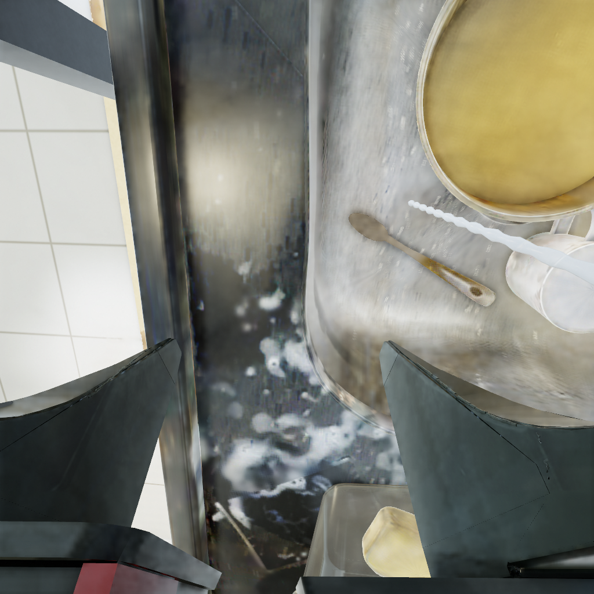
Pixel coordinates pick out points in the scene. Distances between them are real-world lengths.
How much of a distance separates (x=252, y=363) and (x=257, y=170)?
13.1cm

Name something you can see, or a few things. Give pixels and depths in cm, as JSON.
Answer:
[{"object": "metal spoon", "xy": [480, 292], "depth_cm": 39.4}]

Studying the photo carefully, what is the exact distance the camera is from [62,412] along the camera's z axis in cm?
7.9

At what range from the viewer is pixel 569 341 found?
38.3 centimetres

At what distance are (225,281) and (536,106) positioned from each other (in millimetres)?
285

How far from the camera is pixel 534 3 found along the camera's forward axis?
26.5 cm

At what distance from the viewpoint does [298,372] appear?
0.252 meters

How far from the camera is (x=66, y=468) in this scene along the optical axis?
0.081 meters

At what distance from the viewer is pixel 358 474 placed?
0.909ft

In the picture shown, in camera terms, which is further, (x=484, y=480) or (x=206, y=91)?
(x=206, y=91)

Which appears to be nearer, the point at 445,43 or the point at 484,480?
the point at 484,480

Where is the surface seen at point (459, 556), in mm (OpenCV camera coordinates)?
(40, 64, 87)

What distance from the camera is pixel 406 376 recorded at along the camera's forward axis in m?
0.120

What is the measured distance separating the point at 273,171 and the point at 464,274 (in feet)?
0.904

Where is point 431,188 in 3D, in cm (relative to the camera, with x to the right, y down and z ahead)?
(14.0, -11.3, 36.7)

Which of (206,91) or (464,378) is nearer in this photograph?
(206,91)

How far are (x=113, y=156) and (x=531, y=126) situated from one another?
42.73 inches

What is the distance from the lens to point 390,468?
272 mm
